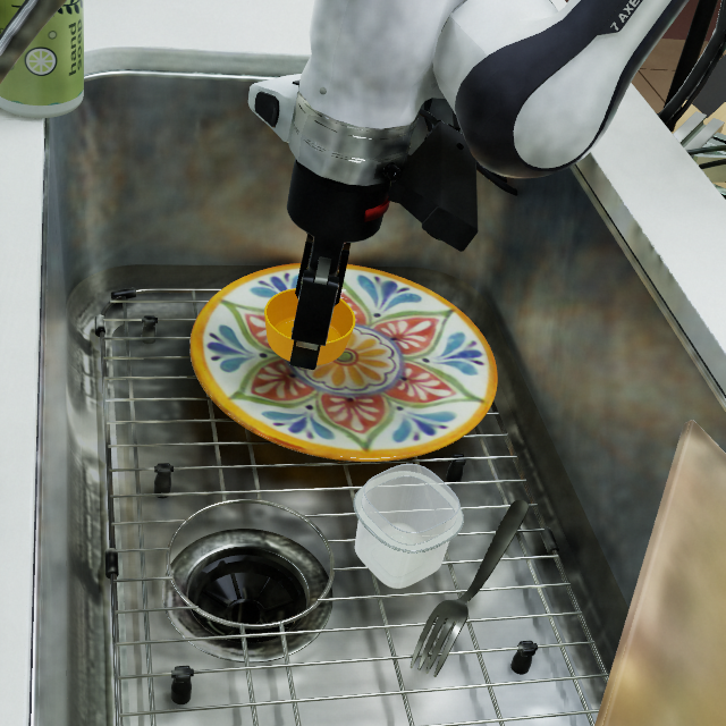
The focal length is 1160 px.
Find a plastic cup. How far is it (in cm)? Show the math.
Pixel: (390, 529)
Opposite edges: (364, 564), (445, 483)
Span in pixels = sqrt((445 - 364)^2 + (564 - 483)^2) = 115 px
True span: about 8.2 cm
Distance from the camera = focal length * true span / span in pixels = 1160 * 8.2 / 115 = 82.7 cm
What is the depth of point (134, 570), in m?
0.83
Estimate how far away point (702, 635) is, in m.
0.22
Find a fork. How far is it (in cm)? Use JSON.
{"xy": [499, 542], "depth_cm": 87.0}
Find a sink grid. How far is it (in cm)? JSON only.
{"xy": [458, 461], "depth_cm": 93.8}
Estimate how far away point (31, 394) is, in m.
0.61
